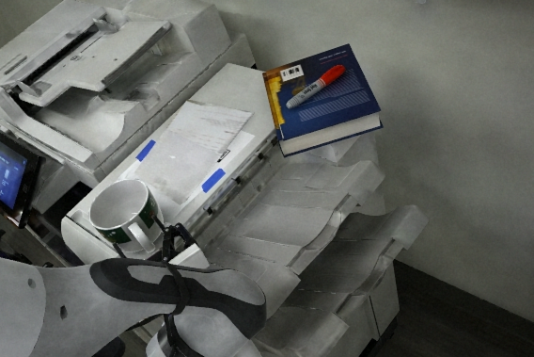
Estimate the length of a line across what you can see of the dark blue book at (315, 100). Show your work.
True span ≈ 19.1 cm
Edges: (271, 114), (368, 84)
Apparent span = √((368 − 271)² + (114 − 84)²) = 102 px
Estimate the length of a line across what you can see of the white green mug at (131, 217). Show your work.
True span ≈ 13.9 cm
Edges: (103, 189), (155, 241)
Apparent span = √((155 − 103)² + (241 − 189)²) = 74 px
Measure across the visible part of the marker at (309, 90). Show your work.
True span ≈ 9.0 cm
Edges: (286, 107), (324, 81)
Apparent span = √((324 − 286)² + (107 − 81)²) = 46 px
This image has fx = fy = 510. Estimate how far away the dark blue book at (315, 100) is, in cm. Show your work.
Distance = focal length × true span / apparent span = 510 × 19.1 / 102 = 95.5 cm
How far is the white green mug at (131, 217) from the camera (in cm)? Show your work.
Distance = focal length × true span / apparent span = 510 × 13.9 / 74 = 95.8 cm
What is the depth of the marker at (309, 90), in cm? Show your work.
Distance = focal length × true span / apparent span = 510 × 9.0 / 46 = 99.8 cm
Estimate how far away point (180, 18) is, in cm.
119.0
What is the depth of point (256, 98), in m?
1.139
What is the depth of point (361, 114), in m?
0.932
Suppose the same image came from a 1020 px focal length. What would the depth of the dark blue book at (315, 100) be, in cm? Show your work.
Distance = focal length × true span / apparent span = 1020 × 19.1 / 102 = 191.0 cm
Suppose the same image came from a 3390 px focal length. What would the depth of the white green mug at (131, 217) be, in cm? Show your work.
Distance = focal length × true span / apparent span = 3390 × 13.9 / 74 = 636.8 cm
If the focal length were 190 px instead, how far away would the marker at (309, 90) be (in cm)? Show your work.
Distance = focal length × true span / apparent span = 190 × 9.0 / 46 = 37.2 cm
